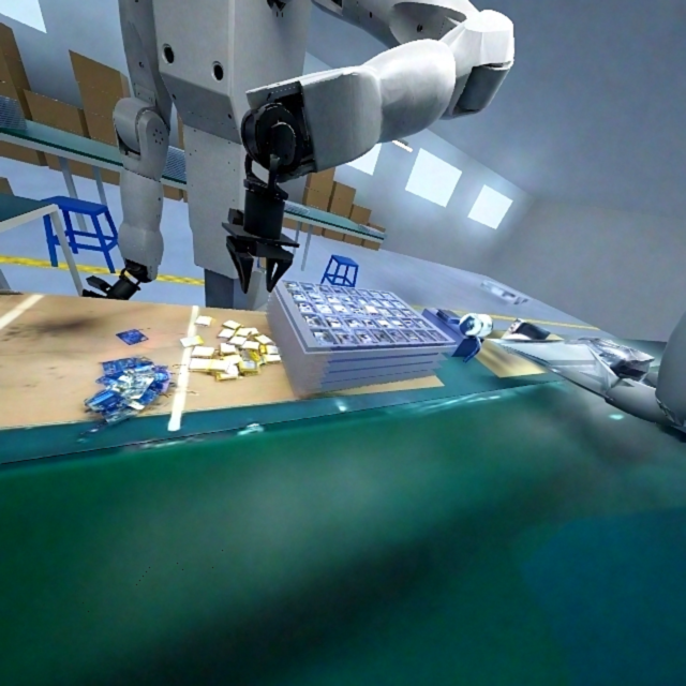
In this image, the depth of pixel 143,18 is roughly 550 mm.
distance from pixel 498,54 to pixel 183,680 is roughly 839 mm
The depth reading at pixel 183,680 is 162 mm.
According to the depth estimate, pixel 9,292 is 381 mm from the camera.
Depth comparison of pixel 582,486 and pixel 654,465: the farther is pixel 654,465.
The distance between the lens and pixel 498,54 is 373 mm.
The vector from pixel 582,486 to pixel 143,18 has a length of 1427 mm.
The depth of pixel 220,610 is 191 mm.
